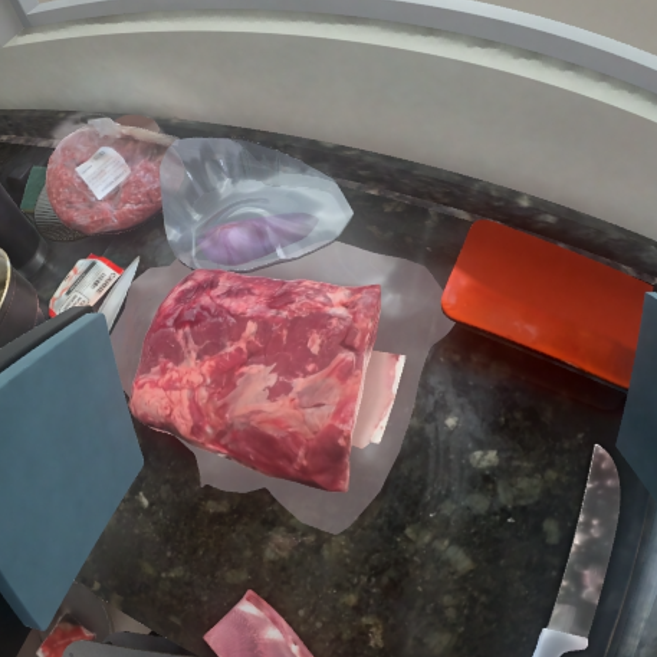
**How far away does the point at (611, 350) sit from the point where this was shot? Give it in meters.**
Around 0.451 meters.

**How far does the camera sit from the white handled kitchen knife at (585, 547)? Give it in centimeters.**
Around 39.7 centimeters.

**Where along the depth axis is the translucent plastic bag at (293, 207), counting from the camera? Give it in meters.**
Around 0.581 meters.

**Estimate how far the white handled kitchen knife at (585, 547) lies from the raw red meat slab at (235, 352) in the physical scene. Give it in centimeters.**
Around 40.9 centimeters.

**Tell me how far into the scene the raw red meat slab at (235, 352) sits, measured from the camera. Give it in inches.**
Around 18.2 inches.

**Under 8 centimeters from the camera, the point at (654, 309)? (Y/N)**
Y.

